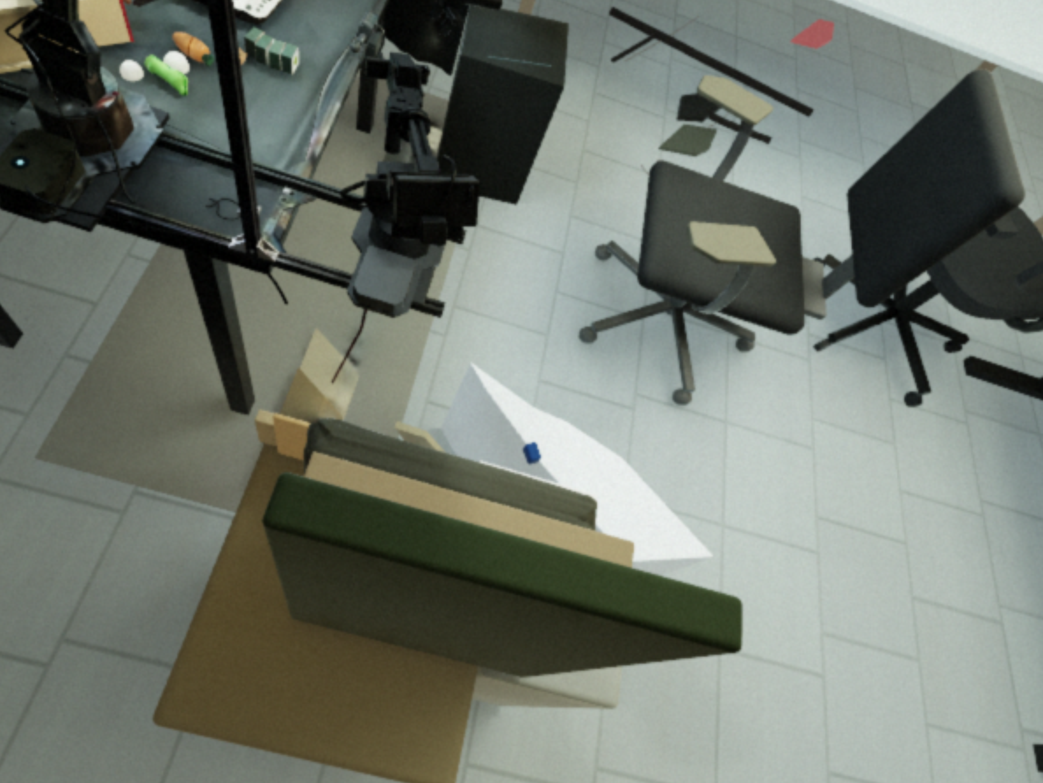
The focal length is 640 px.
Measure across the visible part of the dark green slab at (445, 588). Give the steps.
Actual span: about 34.0 cm
Endpoints: (266, 539), (696, 658)
Apparent span = sqrt((696 - 266)^2 + (658 - 539)^2) = 446 px
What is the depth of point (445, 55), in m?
2.030
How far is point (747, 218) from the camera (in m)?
1.824
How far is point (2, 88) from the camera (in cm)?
104.7
